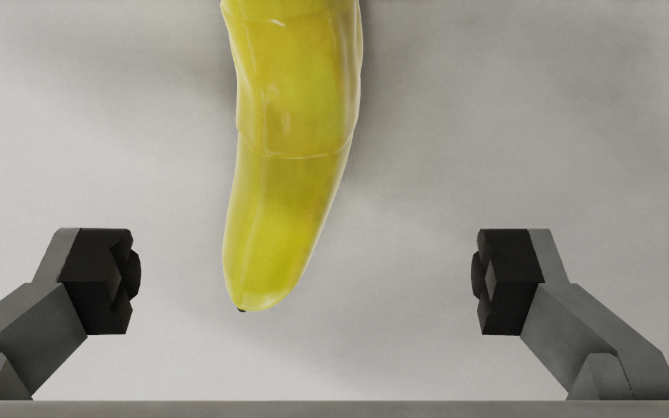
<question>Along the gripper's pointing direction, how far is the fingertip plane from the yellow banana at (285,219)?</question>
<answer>Around 4.4 centimeters.</answer>
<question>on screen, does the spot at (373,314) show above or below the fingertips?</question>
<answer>Below.</answer>
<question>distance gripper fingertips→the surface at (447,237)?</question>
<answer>Around 12.2 centimeters.</answer>
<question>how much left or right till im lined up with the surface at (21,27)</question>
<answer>8.9 centimeters left.</answer>
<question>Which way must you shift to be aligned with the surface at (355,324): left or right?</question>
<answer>Right.</answer>
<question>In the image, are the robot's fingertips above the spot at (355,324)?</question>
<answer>Yes.</answer>
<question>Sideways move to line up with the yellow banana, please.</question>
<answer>0.9 centimeters left.</answer>
